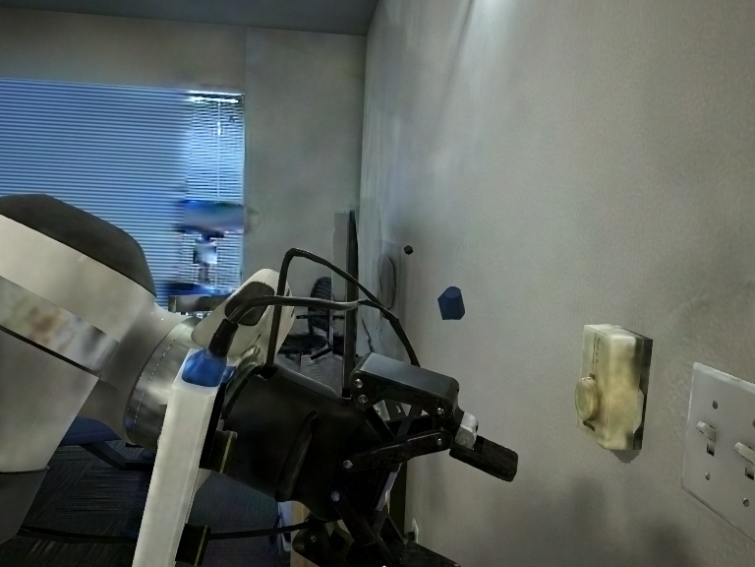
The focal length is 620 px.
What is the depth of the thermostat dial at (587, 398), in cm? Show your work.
True size ~ 4.4 cm
Edges: (587, 377), (587, 421)
Apparent size = 421 - 377 = 44 px
Depth = focal length * true size / apparent size = 620 * 4.4 / 44 = 62.0 cm
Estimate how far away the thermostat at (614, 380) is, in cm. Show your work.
True size ~ 12.5 cm
Edges: (608, 449), (619, 325)
Apparent size = sqrt((619 - 608)**2 + (449 - 325)**2) = 124 px
Depth = focal length * true size / apparent size = 620 * 12.5 / 124 = 62.5 cm
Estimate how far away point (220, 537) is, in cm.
36.9
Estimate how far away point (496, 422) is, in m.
1.079
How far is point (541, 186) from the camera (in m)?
0.907
